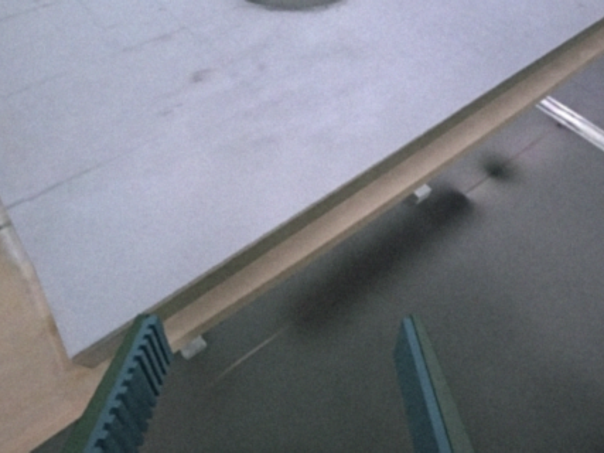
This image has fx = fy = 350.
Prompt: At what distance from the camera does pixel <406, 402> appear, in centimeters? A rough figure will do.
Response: 12 centimeters from the camera.

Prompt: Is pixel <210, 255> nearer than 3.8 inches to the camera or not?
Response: nope

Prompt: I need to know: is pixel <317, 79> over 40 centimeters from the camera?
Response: nope

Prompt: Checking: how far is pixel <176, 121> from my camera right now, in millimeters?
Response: Around 285 millimeters.

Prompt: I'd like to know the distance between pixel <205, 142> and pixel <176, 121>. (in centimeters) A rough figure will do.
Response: It's about 4 centimeters.

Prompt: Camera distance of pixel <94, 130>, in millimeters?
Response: Pixel <94, 130> sits about 279 millimeters away.

